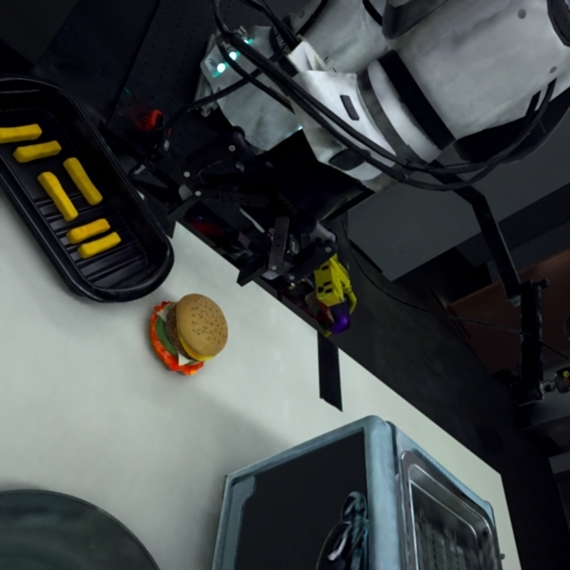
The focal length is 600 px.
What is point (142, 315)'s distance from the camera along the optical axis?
0.622 meters

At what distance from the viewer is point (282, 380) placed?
759 millimetres

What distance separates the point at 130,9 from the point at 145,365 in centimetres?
56.5

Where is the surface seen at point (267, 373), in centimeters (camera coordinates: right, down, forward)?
(-2.2, 11.0, 74.1)

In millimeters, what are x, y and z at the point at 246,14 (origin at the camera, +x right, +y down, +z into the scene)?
(-75, -531, 1176)

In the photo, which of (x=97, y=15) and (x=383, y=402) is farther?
(x=383, y=402)

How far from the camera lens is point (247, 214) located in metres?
0.524

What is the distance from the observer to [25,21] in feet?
6.252

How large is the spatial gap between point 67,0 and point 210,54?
1591mm

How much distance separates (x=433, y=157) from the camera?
0.450 meters

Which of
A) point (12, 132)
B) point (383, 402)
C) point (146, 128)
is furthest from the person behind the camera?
point (383, 402)

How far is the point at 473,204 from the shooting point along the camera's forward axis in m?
1.006

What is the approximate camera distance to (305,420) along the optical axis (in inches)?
29.86

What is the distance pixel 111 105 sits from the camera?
2.431 feet

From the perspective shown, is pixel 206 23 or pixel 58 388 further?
pixel 206 23

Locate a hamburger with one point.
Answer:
(198, 337)

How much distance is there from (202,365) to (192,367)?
1.5cm

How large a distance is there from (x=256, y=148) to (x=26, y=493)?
1.986 feet
